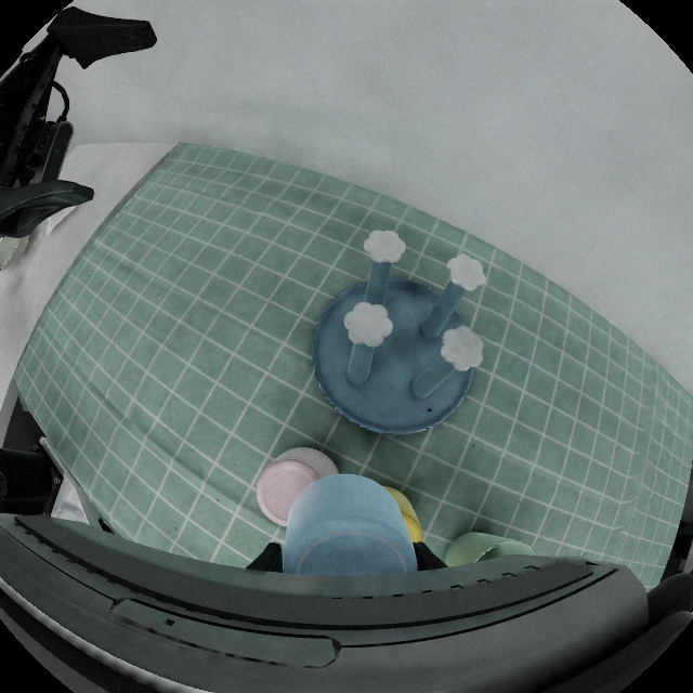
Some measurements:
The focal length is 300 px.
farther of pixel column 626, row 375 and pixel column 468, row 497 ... Pixel column 626, row 375.
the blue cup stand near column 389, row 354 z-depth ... 335 millimetres.
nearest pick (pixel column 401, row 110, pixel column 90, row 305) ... Pixel column 401, row 110.
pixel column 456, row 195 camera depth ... 356 millimetres.
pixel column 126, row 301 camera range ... 362 millimetres.
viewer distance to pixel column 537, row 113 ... 197 millimetres.
